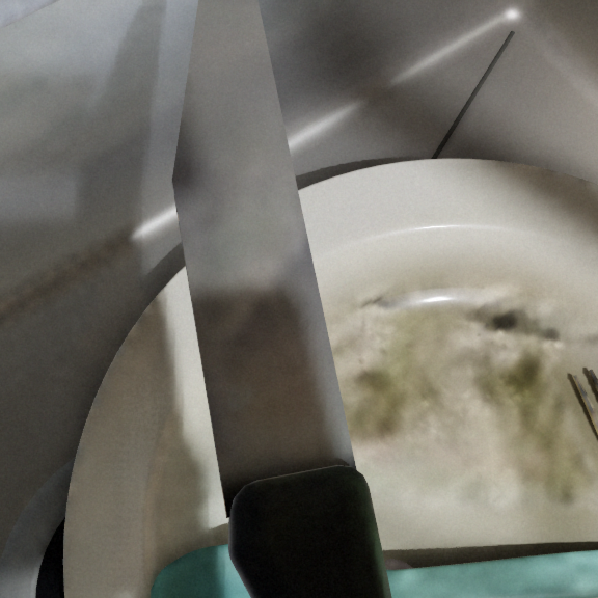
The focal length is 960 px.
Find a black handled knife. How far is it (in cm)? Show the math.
Position in the image: (240, 274)
Opposite edges: (194, 320), (319, 293)
Size in pixels = √((319 - 194)² + (320 - 293)²) = 128 px
Actual size ≈ 2.3 cm
Depth = focal length · actual size / size in pixels = 960 · 2.3 / 128 = 17.2 cm
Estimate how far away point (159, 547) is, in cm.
30.8
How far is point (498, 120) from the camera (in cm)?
41.6
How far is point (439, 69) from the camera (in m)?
0.425
